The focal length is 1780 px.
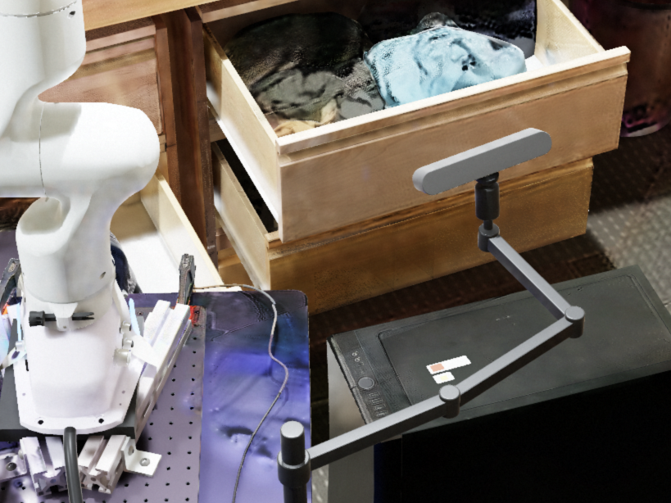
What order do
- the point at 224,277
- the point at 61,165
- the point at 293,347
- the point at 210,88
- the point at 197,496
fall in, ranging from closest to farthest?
the point at 61,165 < the point at 197,496 < the point at 293,347 < the point at 210,88 < the point at 224,277

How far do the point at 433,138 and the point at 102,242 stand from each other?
2.784 ft

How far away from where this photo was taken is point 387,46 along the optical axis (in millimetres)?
3019

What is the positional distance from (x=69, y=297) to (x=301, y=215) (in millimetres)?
740

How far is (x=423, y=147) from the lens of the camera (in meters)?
2.835

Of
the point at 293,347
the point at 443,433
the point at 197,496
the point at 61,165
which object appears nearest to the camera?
the point at 61,165

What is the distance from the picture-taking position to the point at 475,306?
2.846 metres

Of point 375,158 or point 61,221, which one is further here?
point 375,158

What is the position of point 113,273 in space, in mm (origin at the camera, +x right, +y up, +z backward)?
(-273, -27, -2182)

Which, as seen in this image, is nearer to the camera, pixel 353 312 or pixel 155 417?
pixel 155 417

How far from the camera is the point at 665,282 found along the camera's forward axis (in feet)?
11.642

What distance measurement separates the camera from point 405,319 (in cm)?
282.5

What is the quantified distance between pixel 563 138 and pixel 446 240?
289mm

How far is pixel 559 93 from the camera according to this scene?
287.9 centimetres

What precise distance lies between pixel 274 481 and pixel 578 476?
31.09 inches

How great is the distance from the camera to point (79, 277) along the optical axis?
6.975 feet

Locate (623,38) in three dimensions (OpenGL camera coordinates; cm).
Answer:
(60.6, 44.8, -373.8)

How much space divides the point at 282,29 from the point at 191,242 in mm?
415

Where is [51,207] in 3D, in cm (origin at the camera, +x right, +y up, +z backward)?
(-33.8, 5.2, -211.3)

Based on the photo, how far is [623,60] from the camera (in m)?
2.888

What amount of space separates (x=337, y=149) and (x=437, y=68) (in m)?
0.326

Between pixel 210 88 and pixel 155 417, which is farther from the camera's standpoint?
pixel 210 88

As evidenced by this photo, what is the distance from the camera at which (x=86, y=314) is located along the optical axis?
2148mm
